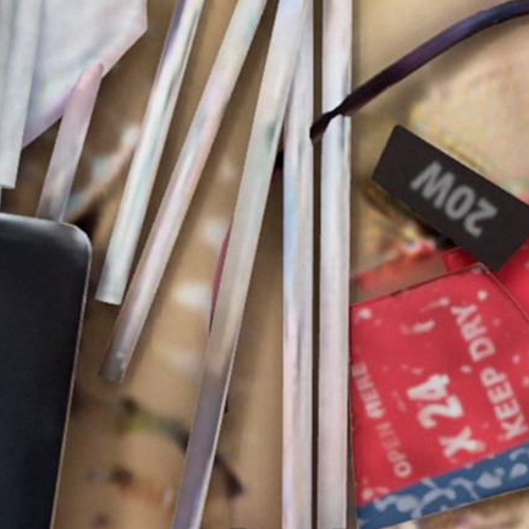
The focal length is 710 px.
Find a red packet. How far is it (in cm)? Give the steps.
Position in the image: (477, 383)
Edge pixels: (428, 278), (455, 508)
Apparent size = √((455 - 428)² + (508 - 278)²) = 232 px
Physical size ≈ 6.3 cm
Depth = focal length × physical size / apparent size = 710 × 6.3 / 232 = 19.3 cm
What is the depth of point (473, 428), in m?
0.19
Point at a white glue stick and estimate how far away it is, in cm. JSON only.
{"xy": [301, 273], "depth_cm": 18.8}
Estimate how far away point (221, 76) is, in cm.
19.0
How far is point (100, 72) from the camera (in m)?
0.19
